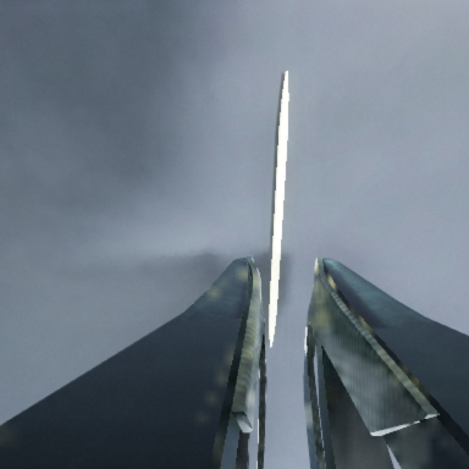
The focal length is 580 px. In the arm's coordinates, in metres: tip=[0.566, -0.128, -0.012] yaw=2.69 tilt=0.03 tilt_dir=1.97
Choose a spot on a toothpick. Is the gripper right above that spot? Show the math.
Toothpick: pixel (276, 246)
Spot straight below the gripper: (274, 248)
Gap right in the picture ≈ 0.000 m
Gap up in the picture ≈ 0.000 m
Picture right, in the arm's axes = (cos(yaw), sin(yaw)) = (cos(2.69), sin(2.69)) = (-0.900, 0.436)
Picture up, in the arm's axes = (-sin(yaw), cos(yaw)) = (-0.436, -0.900)
Move = gap right × picture right + gap up × picture up = 0.000 × (-0.900, 0.436) + 0.000 × (-0.436, -0.900) = (0.000, 0.000) m
Goal = tip + move = (0.566, -0.128) + (0.000, 0.000) = (0.566, -0.128) m
Distance to move = √(0.000² + 0.000²) = 0.000 m
Lined up (within 0.02 m)? 0.000 < 0.02, so yes
